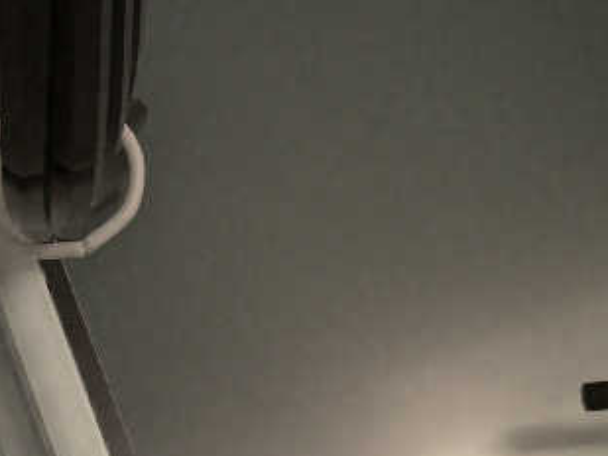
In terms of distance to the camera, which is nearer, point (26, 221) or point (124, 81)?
point (124, 81)

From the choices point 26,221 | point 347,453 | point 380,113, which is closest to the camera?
point 26,221

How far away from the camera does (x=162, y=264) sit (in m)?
0.279

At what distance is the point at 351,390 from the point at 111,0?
0.146 metres

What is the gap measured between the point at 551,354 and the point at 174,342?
73 millimetres

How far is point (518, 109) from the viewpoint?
30.3 cm

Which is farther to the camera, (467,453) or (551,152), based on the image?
(551,152)

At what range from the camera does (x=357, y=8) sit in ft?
0.996

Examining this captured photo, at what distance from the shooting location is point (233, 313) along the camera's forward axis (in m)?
0.279

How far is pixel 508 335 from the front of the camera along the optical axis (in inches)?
11.29

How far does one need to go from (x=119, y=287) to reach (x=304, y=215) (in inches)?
1.53

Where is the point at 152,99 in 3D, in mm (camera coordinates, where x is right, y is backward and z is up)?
(-30, -290, 25)

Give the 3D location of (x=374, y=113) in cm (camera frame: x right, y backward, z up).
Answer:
(1.4, -29.7, 2.3)

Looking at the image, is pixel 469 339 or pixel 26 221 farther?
pixel 469 339

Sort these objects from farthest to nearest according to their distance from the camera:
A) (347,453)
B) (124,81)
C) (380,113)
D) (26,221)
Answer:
(380,113) > (347,453) > (26,221) > (124,81)

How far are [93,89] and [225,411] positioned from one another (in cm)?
12.9

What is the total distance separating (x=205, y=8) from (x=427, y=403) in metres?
0.091

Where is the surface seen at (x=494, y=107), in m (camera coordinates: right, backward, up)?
(0.039, -0.302, 0.025)

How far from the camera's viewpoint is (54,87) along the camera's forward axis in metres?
0.154

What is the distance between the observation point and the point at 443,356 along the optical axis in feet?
0.929

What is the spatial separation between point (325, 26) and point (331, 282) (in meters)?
0.054

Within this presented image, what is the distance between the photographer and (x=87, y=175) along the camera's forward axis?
0.170 metres

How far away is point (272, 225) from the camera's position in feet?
0.937
